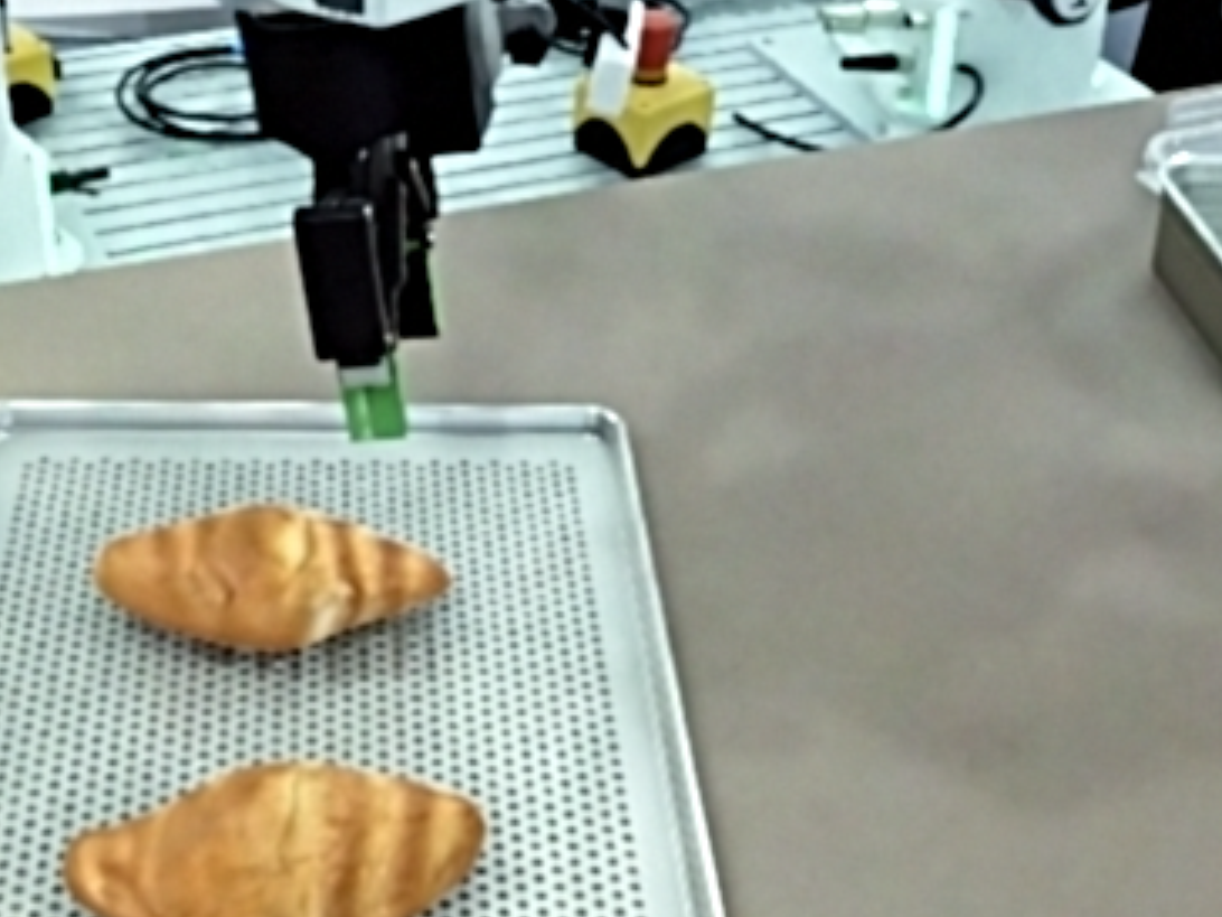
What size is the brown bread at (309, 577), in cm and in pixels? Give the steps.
True size ≈ 14.9 cm
Opposite edges: (91, 577), (453, 577)
Size in the image = 453 - 91 = 362 px
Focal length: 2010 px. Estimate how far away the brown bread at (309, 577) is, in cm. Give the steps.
Depth = focal length × true size / size in the image = 2010 × 14.9 / 362 = 82.7 cm
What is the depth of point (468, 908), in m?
0.725
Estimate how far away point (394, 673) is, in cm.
82.5
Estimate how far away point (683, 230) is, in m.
1.133
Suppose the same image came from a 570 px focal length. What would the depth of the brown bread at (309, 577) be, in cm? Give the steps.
Depth = focal length × true size / size in the image = 570 × 14.9 / 362 = 23.5 cm
